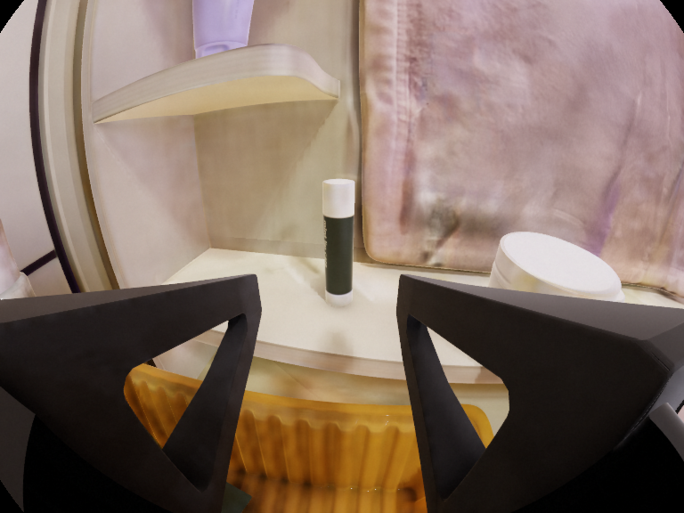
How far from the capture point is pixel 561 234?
160 mm

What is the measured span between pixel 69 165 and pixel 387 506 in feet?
1.294

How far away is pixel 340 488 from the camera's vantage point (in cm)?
13.3

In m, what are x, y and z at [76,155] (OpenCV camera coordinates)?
(-0.271, -0.103, 0.182)

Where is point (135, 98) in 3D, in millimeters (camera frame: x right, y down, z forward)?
(-91, -70, 87)

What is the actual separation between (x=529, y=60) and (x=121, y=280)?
279mm

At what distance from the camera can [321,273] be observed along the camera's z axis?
0.193m

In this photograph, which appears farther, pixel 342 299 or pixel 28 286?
pixel 342 299

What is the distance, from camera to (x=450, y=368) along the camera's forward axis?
11.5 cm

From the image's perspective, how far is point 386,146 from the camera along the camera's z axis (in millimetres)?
161

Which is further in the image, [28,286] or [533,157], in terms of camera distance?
[533,157]

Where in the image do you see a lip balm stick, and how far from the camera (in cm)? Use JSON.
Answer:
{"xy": [344, 229], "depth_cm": 13.7}

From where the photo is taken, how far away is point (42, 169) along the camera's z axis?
175 millimetres

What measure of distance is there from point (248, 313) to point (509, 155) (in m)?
0.160

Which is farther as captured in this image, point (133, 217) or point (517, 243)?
point (133, 217)

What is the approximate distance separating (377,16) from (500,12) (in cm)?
7.4

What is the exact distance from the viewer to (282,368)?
0.234 meters

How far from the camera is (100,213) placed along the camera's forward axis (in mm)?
118
